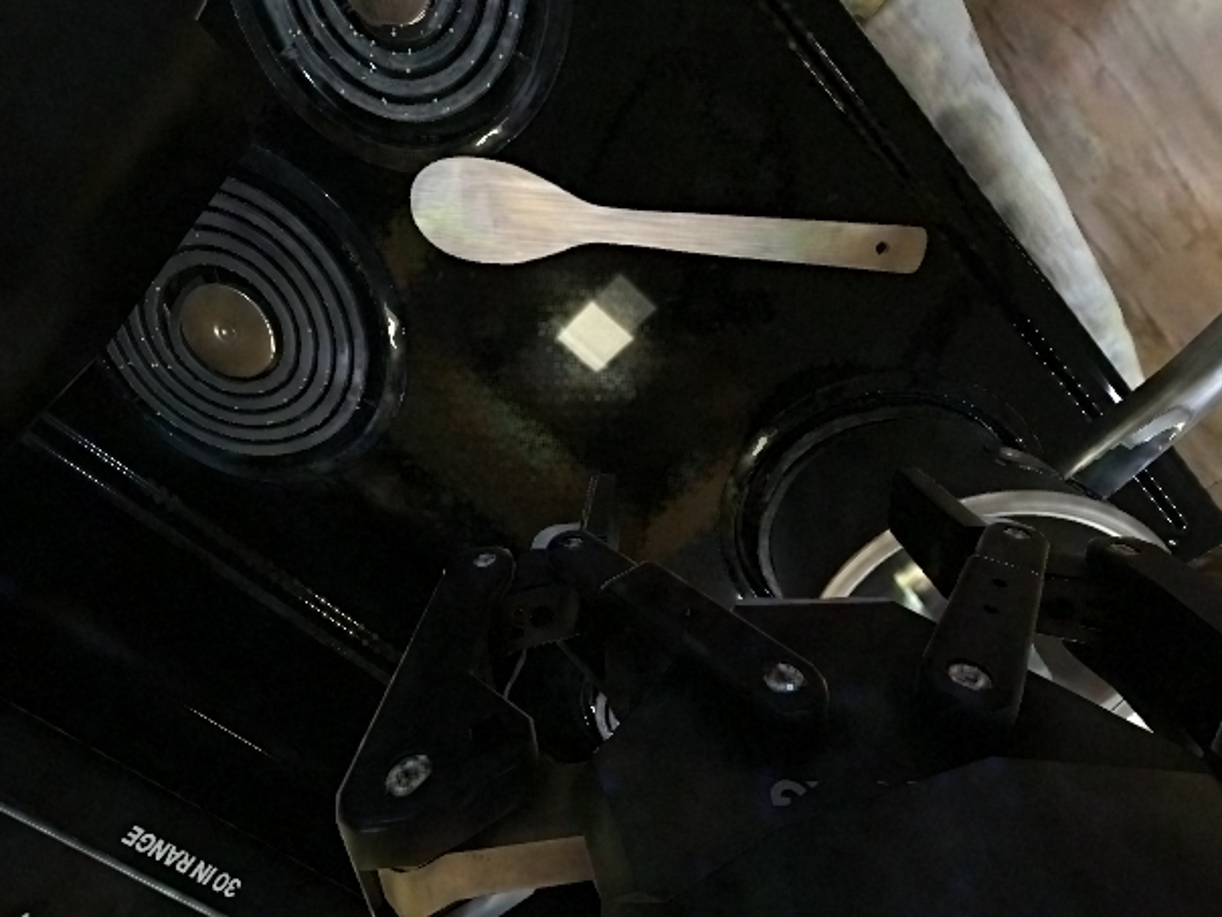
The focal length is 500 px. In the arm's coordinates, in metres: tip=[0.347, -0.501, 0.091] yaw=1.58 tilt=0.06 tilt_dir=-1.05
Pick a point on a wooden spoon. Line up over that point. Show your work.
Wooden spoon: at (518, 225)
Where the gripper would land: (712, 362)
Error right in the image ~ -0.118 m
Error up in the image ~ 0.086 m
Image right, in the arm's axes = (cos(yaw), sin(yaw)) = (cos(1.58), sin(1.58)) = (-0.009, 1.000)
Image up, in the arm's axes = (-sin(yaw), cos(yaw)) = (-1.000, -0.009)
Move = error right * image right + error up * image up = -0.118 * (-0.009, 1.000) + 0.086 * (-1.000, -0.009) = (-0.085, -0.119) m
New position = tip + move = (0.347, -0.501) + (-0.085, -0.119) = (0.262, -0.620) m
Length of the move = sqrt((-0.085)**2 + (-0.119)**2) = 0.146 m
Lined up already (within 0.02 m)? 0.146 >= 0.02, so no
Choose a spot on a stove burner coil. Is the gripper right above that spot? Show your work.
Stove burner coil: at (235, 343)
Where the gripper would land: (712, 362)
Error right in the image ~ -0.318 m
Error up in the image ~ 0.018 m
Image right, in the arm's axes = (cos(yaw), sin(yaw)) = (cos(1.58), sin(1.58)) = (-0.009, 1.000)
Image up, in the arm's axes = (-sin(yaw), cos(yaw)) = (-1.000, -0.009)
Move = error right * image right + error up * image up = -0.318 * (-0.009, 1.000) + 0.018 * (-1.000, -0.009) = (-0.015, -0.318) m
New position = tip + move = (0.347, -0.501) + (-0.015, -0.318) = (0.332, -0.819) m
Length of the move = sqrt((-0.015)**2 + (-0.318)**2) = 0.318 m
Lined up (within 0.02 m)? 0.318 >= 0.02, so no
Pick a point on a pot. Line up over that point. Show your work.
Pot: at (806, 561)
Where the gripper would land: (712, 362)
Error right in the image ~ 0.047 m
Error up in the image ~ -0.087 m
Image right, in the arm's axes = (cos(yaw), sin(yaw)) = (cos(1.58), sin(1.58)) = (-0.009, 1.000)
Image up, in the arm's axes = (-sin(yaw), cos(yaw)) = (-1.000, -0.009)
Move = error right * image right + error up * image up = 0.047 * (-0.009, 1.000) + (-0.087) * (-1.000, -0.009) = (0.087, 0.048) m
New position = tip + move = (0.347, -0.501) + (0.087, 0.048) = (0.434, -0.453) m
Length of the move = sqrt(0.087**2 + 0.048**2) = 0.099 m
Lined up already (within 0.02 m)? 0.099 >= 0.02, so no
